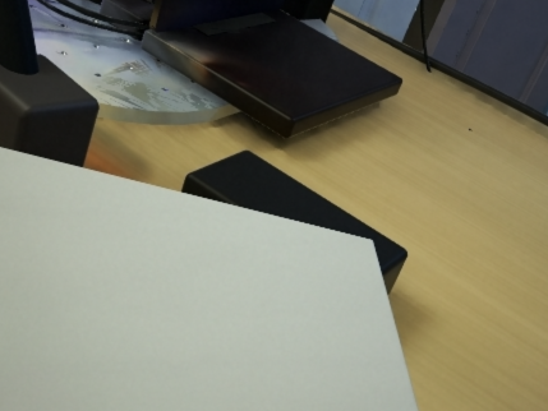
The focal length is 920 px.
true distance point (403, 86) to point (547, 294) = 36 centimetres
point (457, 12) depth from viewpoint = 200 centimetres
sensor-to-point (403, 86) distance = 101 centimetres
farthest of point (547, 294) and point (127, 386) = point (547, 294)
